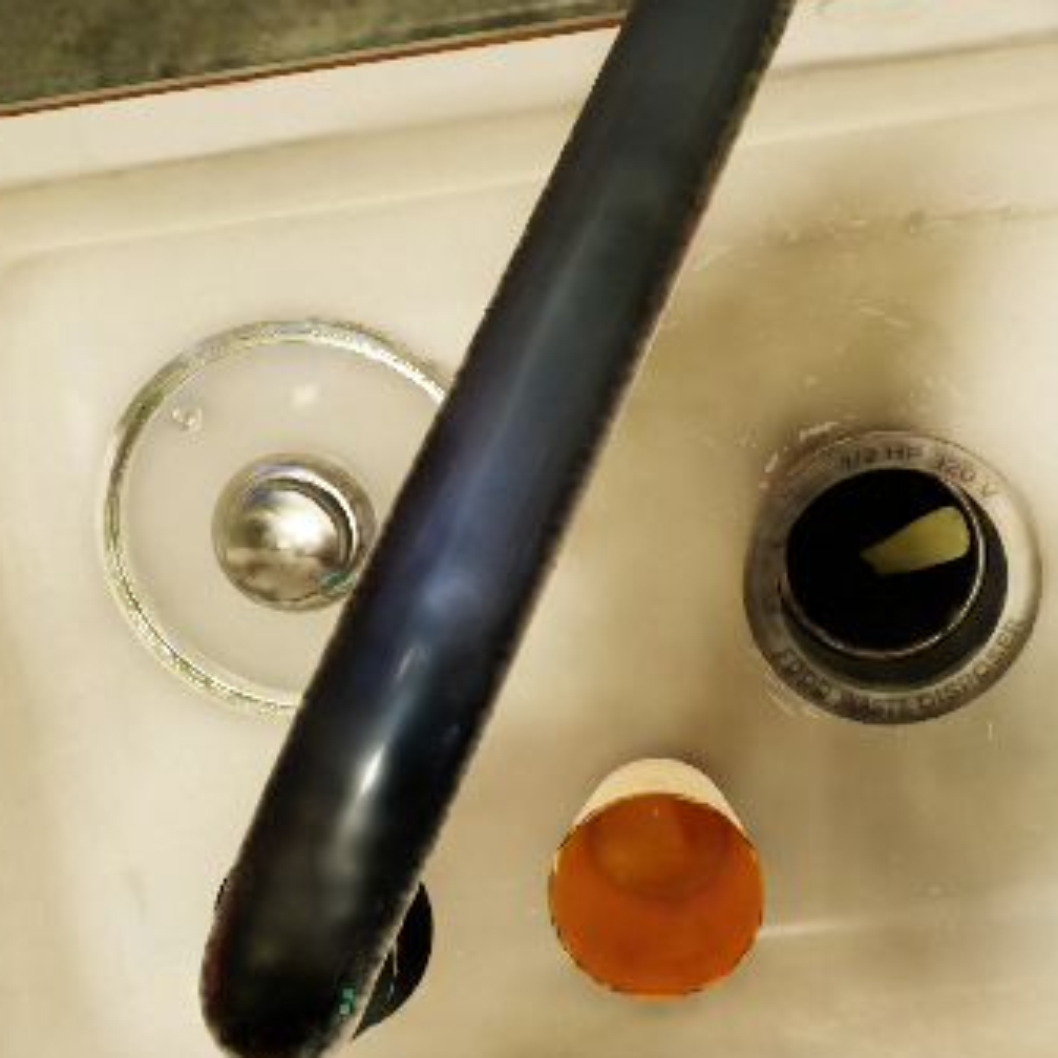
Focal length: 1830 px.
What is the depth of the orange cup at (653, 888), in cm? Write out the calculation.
Actual span ≈ 8.0 cm
Opposite edges: (576, 966), (730, 812)
Span in pixels = sqrt((730 - 576)^2 + (966 - 812)^2) = 218 px
Distance = focal length * actual span / span in pixels = 1830 * 8.0 / 218 = 67.2 cm
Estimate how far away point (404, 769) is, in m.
0.211
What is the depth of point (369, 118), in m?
0.490
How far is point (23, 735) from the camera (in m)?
0.687
